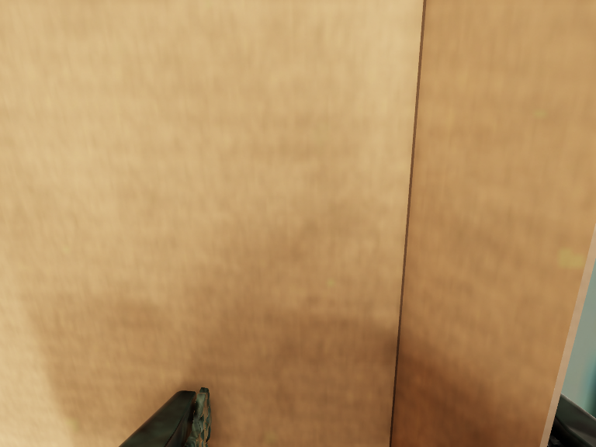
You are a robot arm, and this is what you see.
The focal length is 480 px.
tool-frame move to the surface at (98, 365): Left by 6.2cm / up by 1.1cm / forward by 0.6cm.
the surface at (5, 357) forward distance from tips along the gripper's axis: 1.0cm.
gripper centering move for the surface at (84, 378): Left by 6.6cm / up by 0.6cm.
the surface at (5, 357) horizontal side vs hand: Left.
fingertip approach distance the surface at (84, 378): 0.7cm.
